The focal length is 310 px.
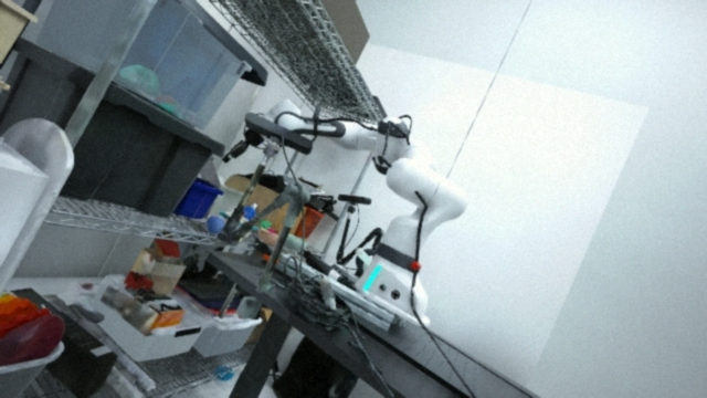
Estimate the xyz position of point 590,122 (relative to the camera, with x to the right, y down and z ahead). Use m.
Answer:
(1.215, -0.394, 1.605)

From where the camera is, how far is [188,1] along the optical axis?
2.532 ft

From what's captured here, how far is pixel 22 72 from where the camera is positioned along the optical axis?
0.867 m

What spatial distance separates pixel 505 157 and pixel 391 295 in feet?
4.095

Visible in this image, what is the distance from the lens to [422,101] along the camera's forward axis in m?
1.931

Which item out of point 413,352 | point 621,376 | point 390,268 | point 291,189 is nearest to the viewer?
point 291,189

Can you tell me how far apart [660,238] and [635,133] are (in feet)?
1.681

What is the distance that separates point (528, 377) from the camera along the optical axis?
1451 millimetres

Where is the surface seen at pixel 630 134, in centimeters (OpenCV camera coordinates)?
(135.9, -31.7, 153.6)

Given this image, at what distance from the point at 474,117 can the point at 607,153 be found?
0.659 metres

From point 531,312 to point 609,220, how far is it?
568 mm

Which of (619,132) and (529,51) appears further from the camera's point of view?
(529,51)

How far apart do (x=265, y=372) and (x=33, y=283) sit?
1.483 metres

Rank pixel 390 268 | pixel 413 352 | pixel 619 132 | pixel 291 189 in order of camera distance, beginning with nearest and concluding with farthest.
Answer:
pixel 291 189, pixel 413 352, pixel 390 268, pixel 619 132

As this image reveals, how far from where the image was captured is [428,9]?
2064mm

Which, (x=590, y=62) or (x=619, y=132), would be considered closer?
(x=619, y=132)

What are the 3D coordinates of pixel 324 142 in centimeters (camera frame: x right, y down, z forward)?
(-19.6, -38.1, 209.5)

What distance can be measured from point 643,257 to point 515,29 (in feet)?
4.522

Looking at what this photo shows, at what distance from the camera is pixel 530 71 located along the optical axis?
5.771 feet

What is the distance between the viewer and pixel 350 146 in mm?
1212

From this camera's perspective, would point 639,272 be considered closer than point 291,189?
No

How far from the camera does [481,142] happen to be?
1761 mm

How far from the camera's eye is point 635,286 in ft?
4.589
